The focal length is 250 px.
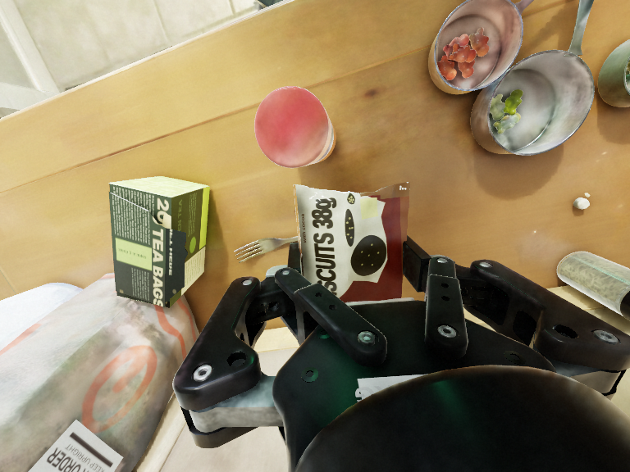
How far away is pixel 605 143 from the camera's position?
25.8cm

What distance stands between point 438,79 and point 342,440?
29.8 cm

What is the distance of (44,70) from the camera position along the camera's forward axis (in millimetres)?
1148

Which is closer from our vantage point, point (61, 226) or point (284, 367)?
point (284, 367)

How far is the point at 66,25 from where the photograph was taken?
109.5cm

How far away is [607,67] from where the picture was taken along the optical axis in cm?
23.0

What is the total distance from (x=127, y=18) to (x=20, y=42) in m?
0.496

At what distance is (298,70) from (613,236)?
0.409 m

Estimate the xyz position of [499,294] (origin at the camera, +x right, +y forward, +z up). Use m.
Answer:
(0.092, 0.122, -0.029)

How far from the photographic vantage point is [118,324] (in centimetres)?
28.0

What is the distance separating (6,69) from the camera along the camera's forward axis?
1.022m

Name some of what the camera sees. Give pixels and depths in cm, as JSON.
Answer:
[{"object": "small measuring cup", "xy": [610, 95], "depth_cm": 23.5}, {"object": "herb jar", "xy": [578, 274], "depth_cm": 27.4}, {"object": "red jelly sweet", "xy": [460, 51], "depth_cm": 23.1}, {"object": "large measuring cup", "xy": [557, 106], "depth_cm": 24.8}, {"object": "tea box", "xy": [155, 233], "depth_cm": 25.7}]

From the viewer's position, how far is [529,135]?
262mm

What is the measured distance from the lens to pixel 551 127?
0.824ft

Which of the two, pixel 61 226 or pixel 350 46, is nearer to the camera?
pixel 350 46

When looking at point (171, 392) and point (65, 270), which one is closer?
point (171, 392)

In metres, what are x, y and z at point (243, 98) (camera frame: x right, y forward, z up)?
(-0.083, 0.285, 0.160)
